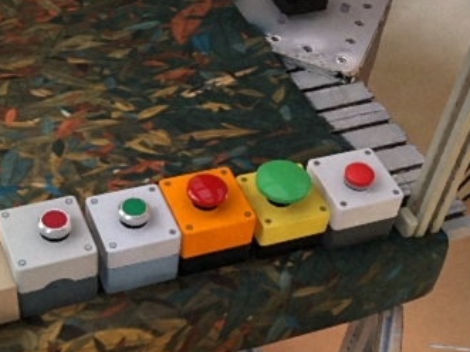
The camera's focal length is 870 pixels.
Based on this photo, what's the distance between the white red button box located at 357,186 and the grey green button box located at 141,216?
Roughly 222 millimeters.
Estimate the white red button box located at 357,186's real width, not how big it looks in the image.
Roughly 78 millimeters.
What does the orange red button box located at 202,220 measure across?
Roughly 75 millimeters.
